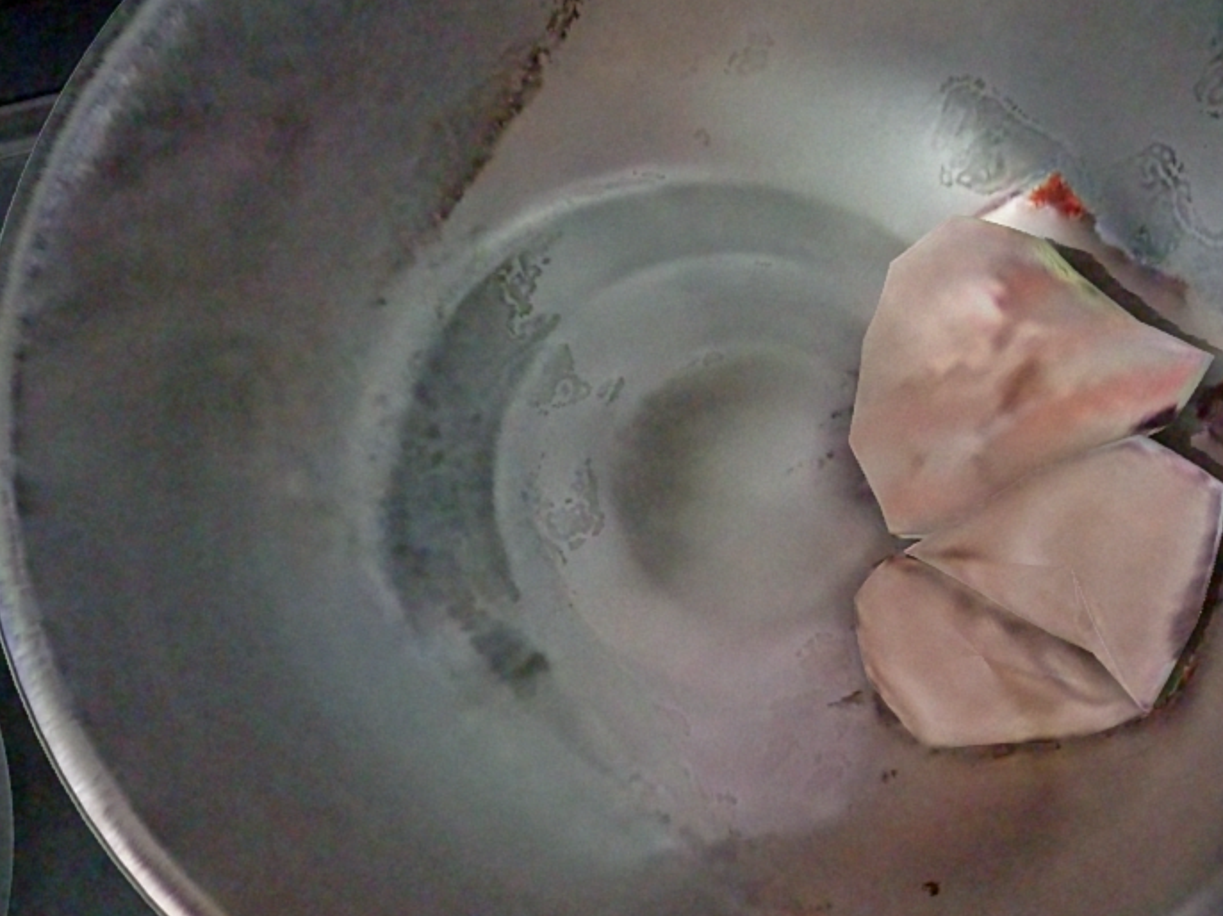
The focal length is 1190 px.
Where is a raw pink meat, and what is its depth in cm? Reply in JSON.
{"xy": [981, 679], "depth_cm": 31.7}
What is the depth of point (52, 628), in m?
0.235
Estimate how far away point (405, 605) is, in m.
0.324
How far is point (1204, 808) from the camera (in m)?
0.254
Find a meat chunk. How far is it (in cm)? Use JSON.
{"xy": [931, 430], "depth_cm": 30.8}
